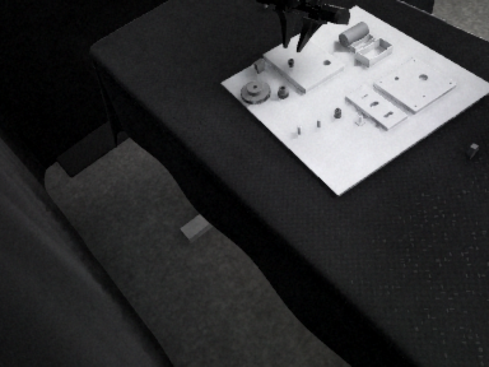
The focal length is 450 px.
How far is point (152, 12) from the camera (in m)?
1.199
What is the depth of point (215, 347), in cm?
145.0
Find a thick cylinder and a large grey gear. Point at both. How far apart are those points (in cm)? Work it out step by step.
Thick cylinder: at (361, 28), depth ≈ 96.8 cm
Large grey gear: at (261, 93), depth ≈ 92.8 cm
Gap in the image plane ≈ 25.9 cm
Depth gap = 96.8 - 92.8 = 4.0 cm
Distance = sqrt(gap in the image plane^2 + depth gap^2) = sqrt(25.9^2 + 4.0^2) = 26.2 cm
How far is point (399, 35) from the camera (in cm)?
98.2
